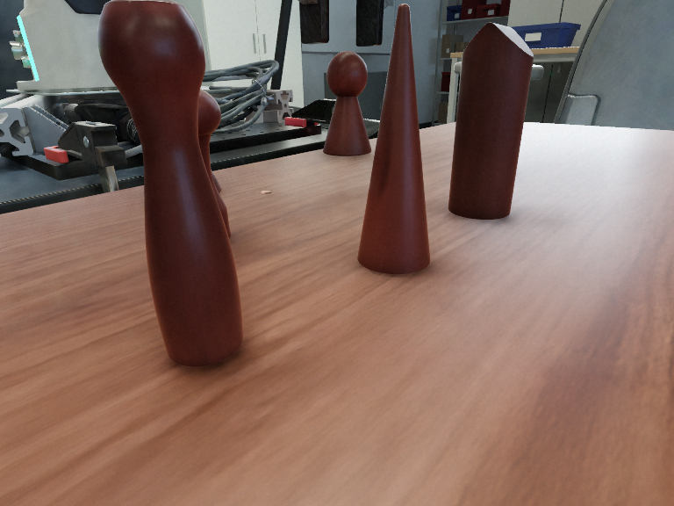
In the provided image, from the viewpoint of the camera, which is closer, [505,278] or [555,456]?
[555,456]

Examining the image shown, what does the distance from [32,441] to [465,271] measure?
11.7 cm

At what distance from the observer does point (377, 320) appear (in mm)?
109

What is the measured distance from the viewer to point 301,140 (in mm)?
487

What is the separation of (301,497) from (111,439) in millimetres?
37

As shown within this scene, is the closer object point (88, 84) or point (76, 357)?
point (76, 357)

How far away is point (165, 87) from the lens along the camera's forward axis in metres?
0.07

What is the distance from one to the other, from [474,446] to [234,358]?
54 millimetres

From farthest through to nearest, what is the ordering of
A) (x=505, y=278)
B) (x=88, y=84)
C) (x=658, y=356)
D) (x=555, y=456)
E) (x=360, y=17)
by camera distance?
(x=88, y=84) > (x=360, y=17) > (x=505, y=278) > (x=658, y=356) > (x=555, y=456)

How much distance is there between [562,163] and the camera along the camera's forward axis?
0.924 feet

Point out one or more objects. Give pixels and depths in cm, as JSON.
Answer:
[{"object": "brown pawn", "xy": [340, 136], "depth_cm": 31.6}, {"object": "tall brown cylinder", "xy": [492, 72], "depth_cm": 15.6}, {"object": "tall thin brown cone", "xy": [400, 208], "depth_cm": 12.7}]

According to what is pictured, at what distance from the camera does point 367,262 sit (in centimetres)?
13.6

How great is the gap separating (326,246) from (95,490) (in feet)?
0.34

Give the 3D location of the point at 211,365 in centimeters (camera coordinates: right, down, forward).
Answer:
(-2.8, 2.5, 9.4)

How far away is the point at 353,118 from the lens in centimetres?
31.4

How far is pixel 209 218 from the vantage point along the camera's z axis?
8.3 cm

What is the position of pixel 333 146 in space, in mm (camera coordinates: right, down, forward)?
(-2, -82, 319)

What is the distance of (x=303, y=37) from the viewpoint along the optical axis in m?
0.29
